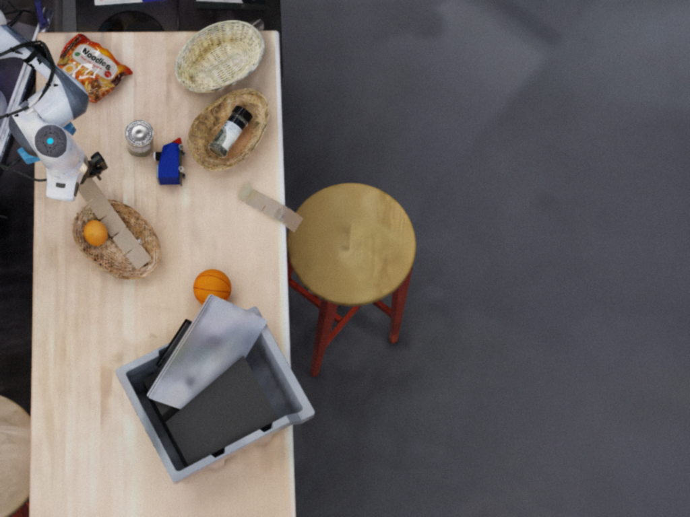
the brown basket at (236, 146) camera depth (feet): 13.6
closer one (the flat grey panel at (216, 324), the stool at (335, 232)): flat grey panel
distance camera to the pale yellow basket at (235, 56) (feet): 13.8
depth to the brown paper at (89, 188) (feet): 13.1
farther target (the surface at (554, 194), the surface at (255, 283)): surface at (554, 194)
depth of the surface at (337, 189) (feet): 14.6
